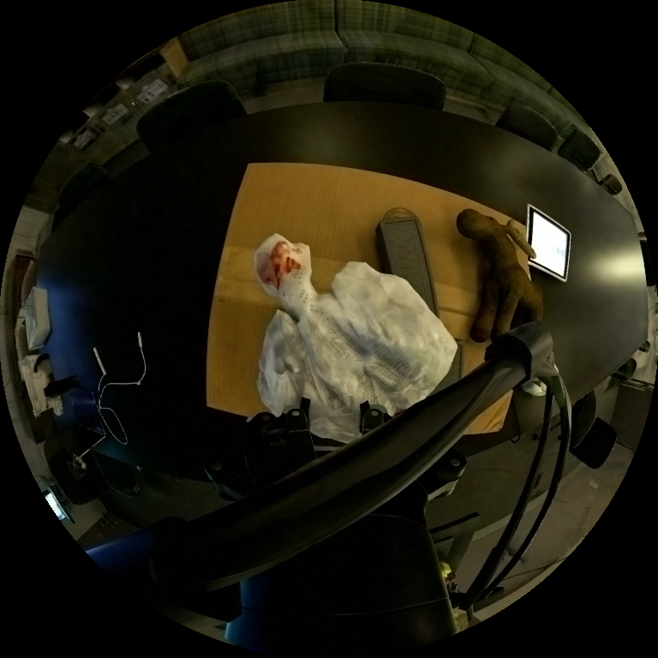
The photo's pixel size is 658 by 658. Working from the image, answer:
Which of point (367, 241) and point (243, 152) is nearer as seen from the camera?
point (367, 241)

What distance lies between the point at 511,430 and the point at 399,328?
804mm

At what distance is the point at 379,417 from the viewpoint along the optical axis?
13.3cm

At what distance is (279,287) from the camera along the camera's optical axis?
5.98 inches

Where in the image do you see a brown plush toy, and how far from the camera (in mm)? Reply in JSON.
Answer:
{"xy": [502, 302], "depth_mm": 228}

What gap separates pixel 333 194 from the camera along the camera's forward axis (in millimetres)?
259

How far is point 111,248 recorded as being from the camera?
51.7 cm

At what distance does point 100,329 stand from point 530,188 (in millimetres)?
1692

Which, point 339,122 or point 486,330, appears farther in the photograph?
point 339,122

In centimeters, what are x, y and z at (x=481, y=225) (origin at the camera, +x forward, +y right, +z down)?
(21.0, 18.3, -12.3)

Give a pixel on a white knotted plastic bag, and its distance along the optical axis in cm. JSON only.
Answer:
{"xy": [326, 349], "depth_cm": 15.1}

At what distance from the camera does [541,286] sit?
52.4cm

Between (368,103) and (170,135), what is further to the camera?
(170,135)

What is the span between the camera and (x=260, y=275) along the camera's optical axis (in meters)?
0.154

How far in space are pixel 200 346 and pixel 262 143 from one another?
0.619 meters

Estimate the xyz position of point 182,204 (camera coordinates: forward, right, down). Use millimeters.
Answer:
(512, -438, -373)

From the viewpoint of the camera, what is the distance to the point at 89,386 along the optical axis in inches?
21.56

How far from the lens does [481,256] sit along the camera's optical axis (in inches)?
10.34

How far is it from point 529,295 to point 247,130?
0.835 metres
